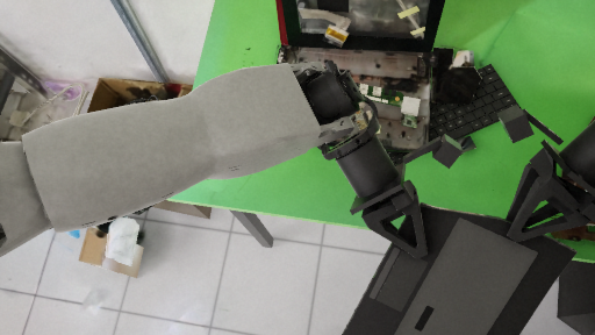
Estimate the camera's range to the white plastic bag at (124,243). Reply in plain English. It's about 1.242 meters away.
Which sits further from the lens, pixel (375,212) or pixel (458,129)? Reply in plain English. It's pixel (458,129).
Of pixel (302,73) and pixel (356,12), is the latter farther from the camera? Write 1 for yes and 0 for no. 1
